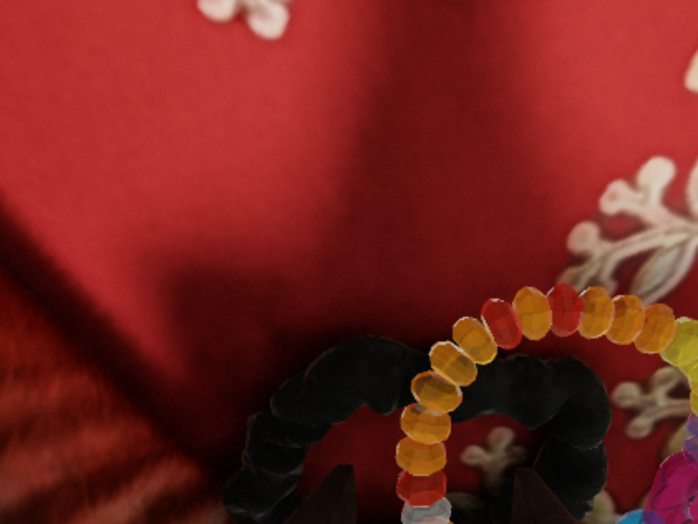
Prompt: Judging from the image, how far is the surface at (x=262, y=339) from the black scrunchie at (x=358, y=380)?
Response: 2.3cm or so.

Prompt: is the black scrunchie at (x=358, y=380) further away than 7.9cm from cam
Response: yes

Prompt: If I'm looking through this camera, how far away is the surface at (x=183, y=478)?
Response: Approximately 11.7cm.

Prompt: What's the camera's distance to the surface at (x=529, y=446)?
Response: The surface at (x=529, y=446) sits about 11.3cm away.

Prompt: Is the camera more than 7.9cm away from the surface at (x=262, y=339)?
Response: yes

